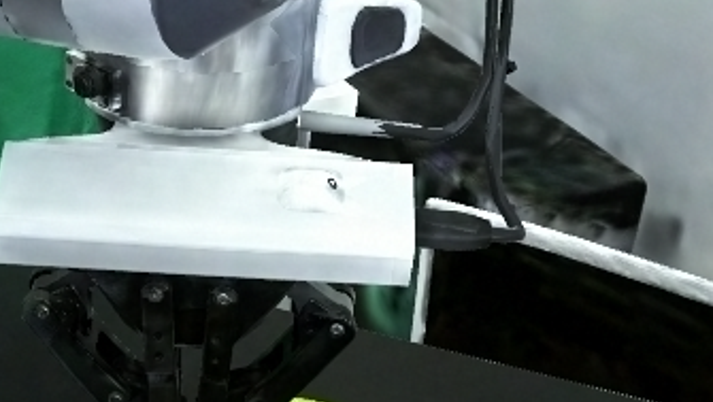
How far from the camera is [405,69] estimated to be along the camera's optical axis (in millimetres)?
1929

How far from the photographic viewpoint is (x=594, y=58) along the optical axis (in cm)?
197.4

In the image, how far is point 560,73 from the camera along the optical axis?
2033 mm

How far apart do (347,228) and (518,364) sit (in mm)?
1078

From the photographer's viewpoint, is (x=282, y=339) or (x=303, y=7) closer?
(x=303, y=7)

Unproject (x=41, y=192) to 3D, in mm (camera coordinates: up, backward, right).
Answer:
(3, -513, -99)

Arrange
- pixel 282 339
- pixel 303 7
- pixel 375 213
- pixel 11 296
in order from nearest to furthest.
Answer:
pixel 375 213 < pixel 303 7 < pixel 282 339 < pixel 11 296

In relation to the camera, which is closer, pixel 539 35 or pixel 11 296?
pixel 11 296

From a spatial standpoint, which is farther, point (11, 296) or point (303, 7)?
point (11, 296)

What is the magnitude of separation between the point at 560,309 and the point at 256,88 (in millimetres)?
996

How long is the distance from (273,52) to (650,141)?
1.414 m

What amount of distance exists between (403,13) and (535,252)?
3.003 ft

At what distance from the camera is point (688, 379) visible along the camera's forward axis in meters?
1.455

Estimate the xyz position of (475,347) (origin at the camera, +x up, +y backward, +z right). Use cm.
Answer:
(-14.0, -158.5, 11.4)

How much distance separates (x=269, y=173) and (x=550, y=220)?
1.192m

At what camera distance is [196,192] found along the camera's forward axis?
0.519 meters

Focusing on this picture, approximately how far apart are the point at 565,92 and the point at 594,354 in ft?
1.933

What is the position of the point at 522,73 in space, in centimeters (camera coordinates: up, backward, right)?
(16.2, -209.7, 21.1)

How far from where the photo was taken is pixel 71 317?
2.052 ft

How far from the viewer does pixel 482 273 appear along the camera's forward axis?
1547 mm

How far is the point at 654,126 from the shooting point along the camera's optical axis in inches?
75.06

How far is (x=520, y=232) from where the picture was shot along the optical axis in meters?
0.543

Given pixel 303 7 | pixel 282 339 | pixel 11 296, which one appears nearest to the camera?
pixel 303 7
